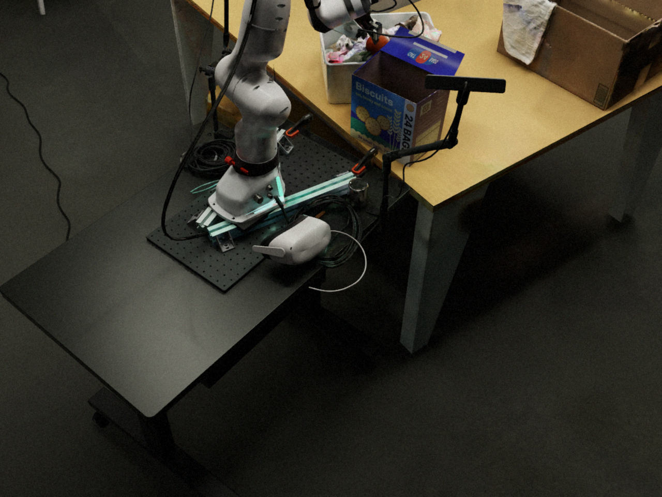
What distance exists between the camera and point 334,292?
2.965 metres

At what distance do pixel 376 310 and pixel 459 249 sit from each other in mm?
532

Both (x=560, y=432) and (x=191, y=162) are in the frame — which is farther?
(x=560, y=432)

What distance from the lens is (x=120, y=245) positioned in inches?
83.07

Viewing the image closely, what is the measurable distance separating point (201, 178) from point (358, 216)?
19.40 inches

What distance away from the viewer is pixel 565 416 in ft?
8.556

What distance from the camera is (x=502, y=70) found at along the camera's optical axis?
8.826ft

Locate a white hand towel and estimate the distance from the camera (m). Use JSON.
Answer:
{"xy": [522, 23], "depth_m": 2.575}

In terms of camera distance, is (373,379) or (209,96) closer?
(373,379)

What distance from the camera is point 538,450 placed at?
251.9cm

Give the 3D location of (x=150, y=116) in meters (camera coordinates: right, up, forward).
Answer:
(-0.869, 0.636, 3.700)

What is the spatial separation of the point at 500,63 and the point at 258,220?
1.164 m

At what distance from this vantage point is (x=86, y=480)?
2.428m

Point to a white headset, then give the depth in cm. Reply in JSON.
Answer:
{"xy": [289, 250], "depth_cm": 195.6}

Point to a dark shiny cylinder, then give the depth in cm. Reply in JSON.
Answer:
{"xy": [357, 198], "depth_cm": 217.4}

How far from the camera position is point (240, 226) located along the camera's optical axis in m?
2.075

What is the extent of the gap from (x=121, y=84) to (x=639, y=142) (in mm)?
2464

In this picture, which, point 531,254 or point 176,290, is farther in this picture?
point 531,254

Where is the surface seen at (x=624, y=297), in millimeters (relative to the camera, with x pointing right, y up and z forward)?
(1132, -191, 2967)

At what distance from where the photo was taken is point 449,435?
2.552 metres
